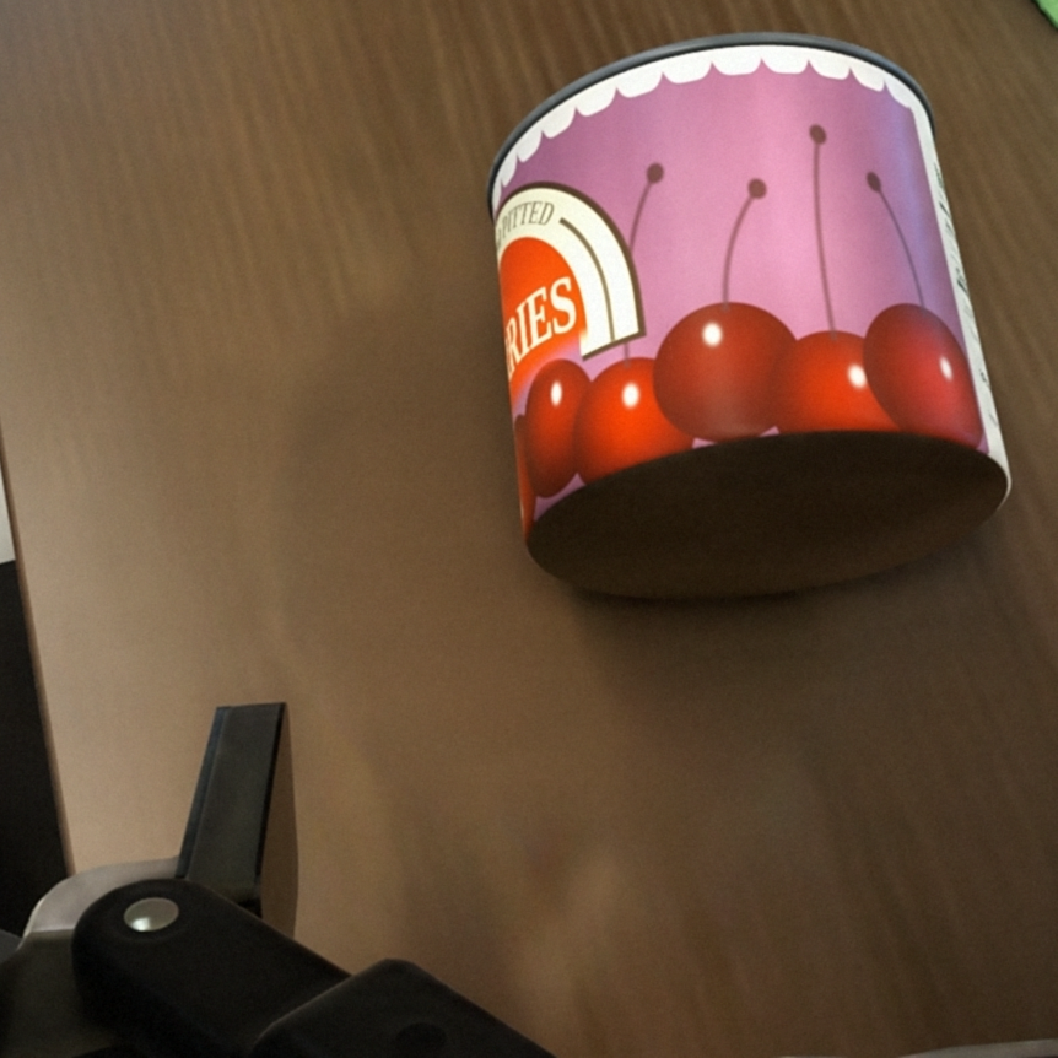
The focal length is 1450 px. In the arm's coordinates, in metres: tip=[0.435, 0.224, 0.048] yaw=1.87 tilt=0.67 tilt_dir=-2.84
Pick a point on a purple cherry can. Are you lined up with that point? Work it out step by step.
Purple cherry can: at (779, 241)
Where the gripper would land, going straight down: (618, 788)
Error right in the picture ≈ 0.018 m
Error up in the picture ≈ 0.052 m
Picture right, in the arm's axes = (cos(yaw), sin(yaw)) = (cos(1.87), sin(1.87)) = (-0.295, 0.956)
Picture up, in the arm's axes = (-sin(yaw), cos(yaw)) = (-0.956, -0.295)
Move = error right × picture right + error up × picture up = 0.018 × (-0.295, 0.956) + 0.052 × (-0.956, -0.295) = (-0.055, 0.002) m
New position = tip + move = (0.435, 0.224) + (-0.055, 0.002) = (0.380, 0.226) m
Length of the move = √((-0.055)² + 0.002²) = 0.055 m
Lined up (within 0.02 m)? 0.055 ≥ 0.02, so no
